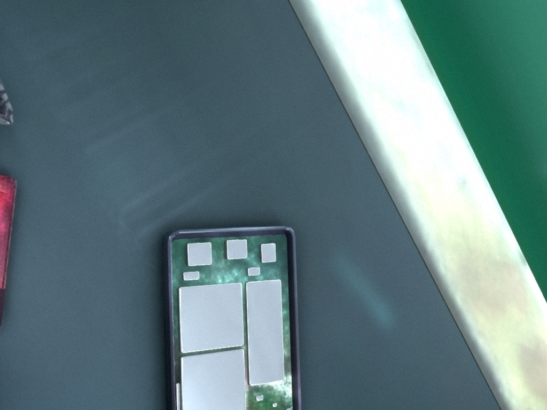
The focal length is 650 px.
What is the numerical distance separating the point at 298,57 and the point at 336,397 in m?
0.136

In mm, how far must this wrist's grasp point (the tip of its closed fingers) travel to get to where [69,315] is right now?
45

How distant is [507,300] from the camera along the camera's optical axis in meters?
0.298

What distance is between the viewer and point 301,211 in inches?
9.99

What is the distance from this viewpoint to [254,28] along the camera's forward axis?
0.816ft

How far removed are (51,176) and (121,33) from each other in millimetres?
56

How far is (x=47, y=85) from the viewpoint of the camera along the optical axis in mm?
214

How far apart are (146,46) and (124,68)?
1.2cm

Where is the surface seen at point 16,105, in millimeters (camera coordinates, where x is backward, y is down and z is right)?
(-209, -32, -83)

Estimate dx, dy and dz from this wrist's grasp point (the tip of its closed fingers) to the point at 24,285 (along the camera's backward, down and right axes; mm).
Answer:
(-24, 18, 6)

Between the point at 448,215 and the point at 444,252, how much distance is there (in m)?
0.016

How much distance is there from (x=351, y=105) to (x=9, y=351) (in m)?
0.158

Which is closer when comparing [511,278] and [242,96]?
[242,96]

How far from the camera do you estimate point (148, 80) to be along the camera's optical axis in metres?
0.229

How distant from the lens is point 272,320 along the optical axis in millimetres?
238

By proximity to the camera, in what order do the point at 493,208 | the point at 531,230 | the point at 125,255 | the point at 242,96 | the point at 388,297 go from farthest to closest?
the point at 531,230, the point at 493,208, the point at 388,297, the point at 242,96, the point at 125,255

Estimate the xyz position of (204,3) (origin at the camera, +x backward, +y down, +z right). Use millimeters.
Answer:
(-240, -75, -26)

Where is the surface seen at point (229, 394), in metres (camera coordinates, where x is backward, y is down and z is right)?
(-0.229, 0.067, -0.015)

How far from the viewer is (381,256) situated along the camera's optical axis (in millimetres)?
270

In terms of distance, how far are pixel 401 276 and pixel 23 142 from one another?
0.518 feet

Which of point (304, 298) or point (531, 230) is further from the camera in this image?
point (531, 230)

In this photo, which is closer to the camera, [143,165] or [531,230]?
[143,165]

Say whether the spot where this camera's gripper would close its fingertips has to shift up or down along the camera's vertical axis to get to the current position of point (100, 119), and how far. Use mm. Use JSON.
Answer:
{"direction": "up", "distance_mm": 37}

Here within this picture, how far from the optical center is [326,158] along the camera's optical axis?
26.0 cm

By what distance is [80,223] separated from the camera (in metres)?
0.217

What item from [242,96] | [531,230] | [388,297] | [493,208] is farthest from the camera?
[531,230]
